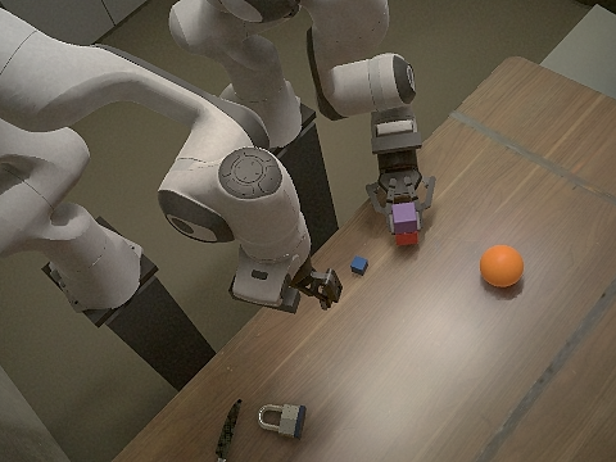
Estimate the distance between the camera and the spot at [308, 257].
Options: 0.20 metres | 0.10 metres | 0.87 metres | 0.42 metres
0.87 metres
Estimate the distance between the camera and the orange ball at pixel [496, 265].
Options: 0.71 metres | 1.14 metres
1.14 metres
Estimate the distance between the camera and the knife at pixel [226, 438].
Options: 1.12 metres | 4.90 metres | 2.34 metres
1.12 metres
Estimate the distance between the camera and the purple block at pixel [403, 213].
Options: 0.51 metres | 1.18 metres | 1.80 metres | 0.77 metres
1.18 metres
